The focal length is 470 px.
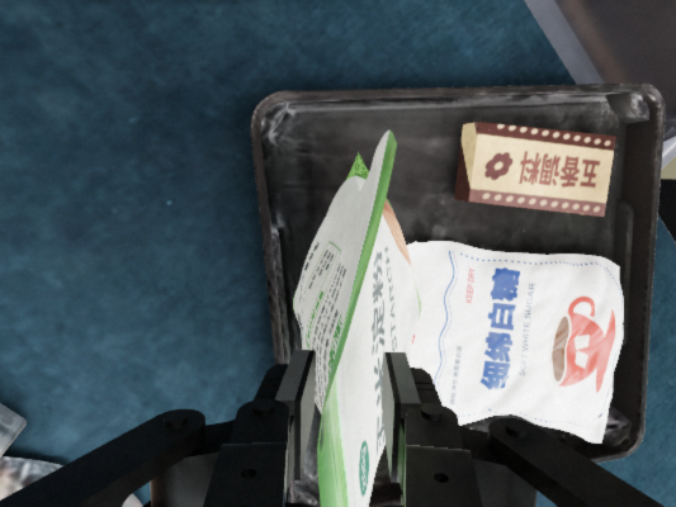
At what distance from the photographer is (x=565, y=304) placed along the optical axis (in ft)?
1.048

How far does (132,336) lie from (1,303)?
0.246 feet

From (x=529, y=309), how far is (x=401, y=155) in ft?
0.457

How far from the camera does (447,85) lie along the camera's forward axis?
0.318 metres

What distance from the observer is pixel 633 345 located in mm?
359

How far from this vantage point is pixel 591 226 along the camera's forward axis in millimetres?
353

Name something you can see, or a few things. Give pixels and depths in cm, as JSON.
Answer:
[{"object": "seasoning box", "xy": [553, 170], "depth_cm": 31.4}]

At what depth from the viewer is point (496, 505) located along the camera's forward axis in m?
0.101

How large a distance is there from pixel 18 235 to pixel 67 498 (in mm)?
256

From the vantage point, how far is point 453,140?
321 mm

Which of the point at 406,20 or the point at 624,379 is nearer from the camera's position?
the point at 406,20

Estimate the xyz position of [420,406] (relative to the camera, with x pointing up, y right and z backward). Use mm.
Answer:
(-37, 20, -113)

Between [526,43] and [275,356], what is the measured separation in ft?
0.897

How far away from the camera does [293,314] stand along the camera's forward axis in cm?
32.1

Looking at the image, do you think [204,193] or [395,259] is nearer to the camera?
[395,259]

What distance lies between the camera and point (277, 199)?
30.5 centimetres

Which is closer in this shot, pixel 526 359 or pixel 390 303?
pixel 390 303

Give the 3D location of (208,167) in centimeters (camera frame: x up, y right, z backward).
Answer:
(5.4, -8.1, -30.0)
